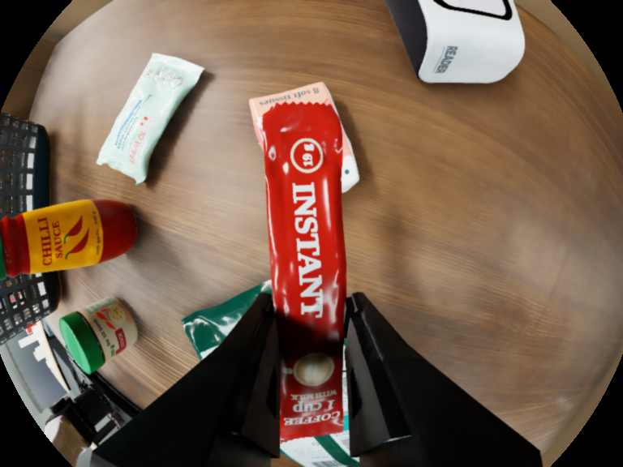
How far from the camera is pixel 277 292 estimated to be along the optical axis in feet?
0.260

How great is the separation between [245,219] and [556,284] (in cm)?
31.3

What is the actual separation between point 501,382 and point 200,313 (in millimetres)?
330

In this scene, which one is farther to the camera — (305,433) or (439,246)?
(439,246)

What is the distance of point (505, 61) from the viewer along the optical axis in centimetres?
8.9

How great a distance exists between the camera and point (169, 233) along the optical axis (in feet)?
0.593

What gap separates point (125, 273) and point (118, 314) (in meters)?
0.048

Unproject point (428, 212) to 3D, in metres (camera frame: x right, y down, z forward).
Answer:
(0.085, -0.015, 0.151)

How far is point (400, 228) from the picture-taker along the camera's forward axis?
0.155 meters

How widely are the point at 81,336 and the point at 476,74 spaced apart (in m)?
0.411

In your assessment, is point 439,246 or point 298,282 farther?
point 439,246

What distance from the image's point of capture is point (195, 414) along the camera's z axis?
0.028 m

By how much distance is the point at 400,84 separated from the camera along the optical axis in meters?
0.141

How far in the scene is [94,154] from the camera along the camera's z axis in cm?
18.7

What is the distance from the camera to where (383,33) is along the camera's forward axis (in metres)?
0.135

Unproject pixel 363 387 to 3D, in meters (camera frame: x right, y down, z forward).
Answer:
(0.013, 0.039, 0.048)

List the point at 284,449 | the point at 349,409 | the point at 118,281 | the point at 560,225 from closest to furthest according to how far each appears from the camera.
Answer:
the point at 349,409, the point at 560,225, the point at 284,449, the point at 118,281
